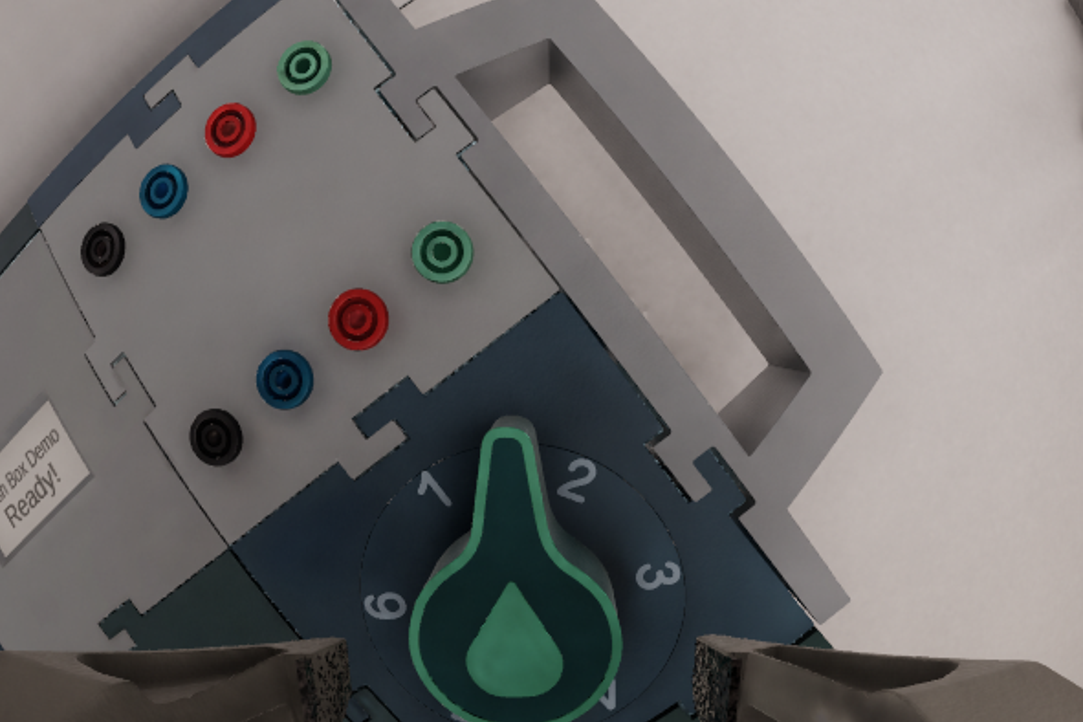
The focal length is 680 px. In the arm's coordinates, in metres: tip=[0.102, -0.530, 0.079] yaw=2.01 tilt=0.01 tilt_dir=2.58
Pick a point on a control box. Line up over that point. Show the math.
Control box: at (319, 453)
Where the gripper would land: (523, 639)
Gap right in the picture ≈ -0.046 m
Gap up in the picture ≈ 0.032 m
Picture right, in the arm's axes = (cos(yaw), sin(yaw)) = (cos(2.01), sin(2.01)) = (-0.425, 0.905)
Picture up, in the arm's axes = (-sin(yaw), cos(yaw)) = (-0.905, -0.425)
Move = gap right · picture right + gap up · picture up = -0.046 · (-0.425, 0.905) + 0.032 · (-0.905, -0.425) = (-0.009, -0.055) m
Goal = tip + move = (0.102, -0.530) + (-0.009, -0.055) = (0.093, -0.585) m
Length of the move = √((-0.009)² + (-0.055)²) = 0.056 m
Lined up before moving (within 0.02 m)? 0.056 ≥ 0.02, so no
